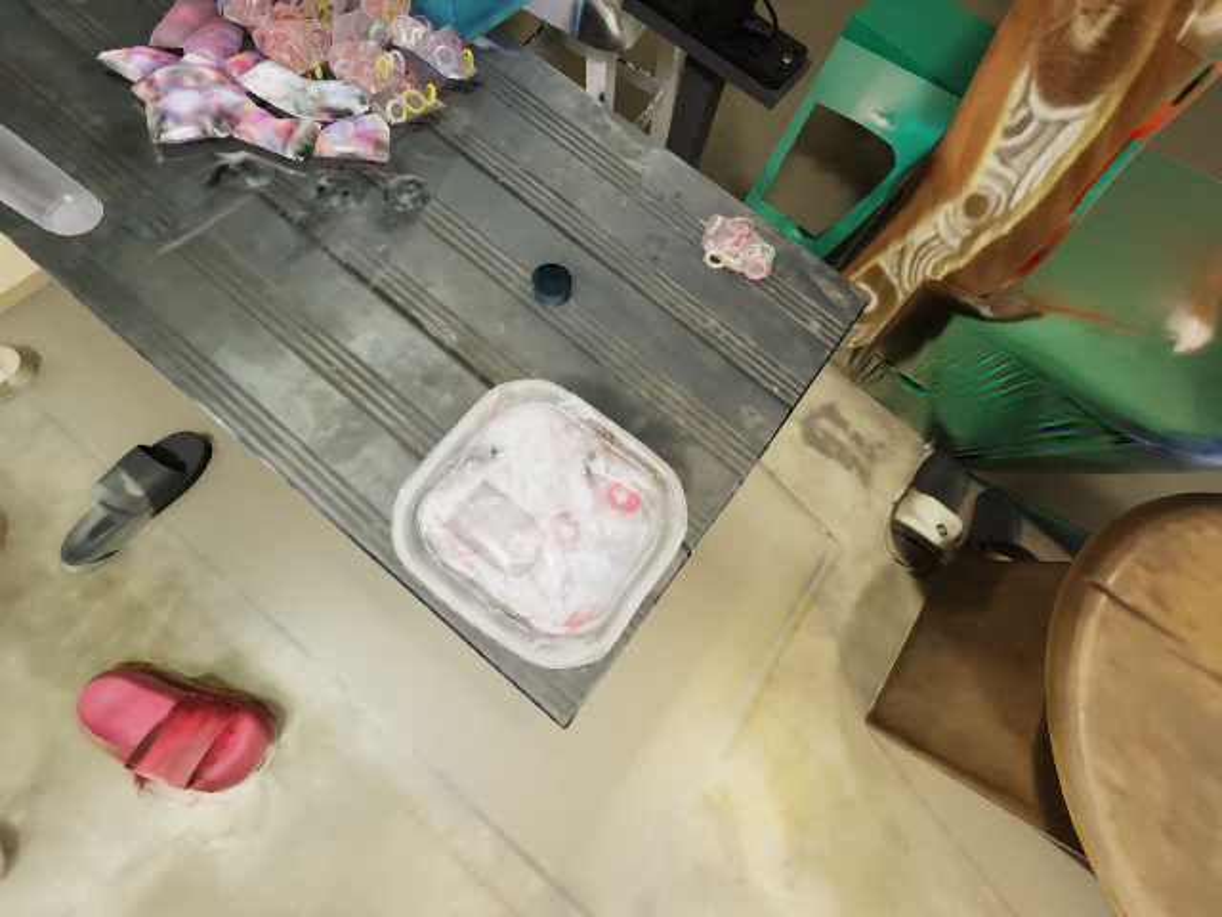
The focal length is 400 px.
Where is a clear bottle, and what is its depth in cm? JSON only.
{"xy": [35, 188], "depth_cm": 30.3}
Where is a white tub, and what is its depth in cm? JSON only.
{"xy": [522, 640], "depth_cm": 22.5}
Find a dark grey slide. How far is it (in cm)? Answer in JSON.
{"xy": [125, 484], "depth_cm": 62.9}
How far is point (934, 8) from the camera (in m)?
0.721
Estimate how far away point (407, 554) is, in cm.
22.3
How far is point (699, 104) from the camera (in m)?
0.508
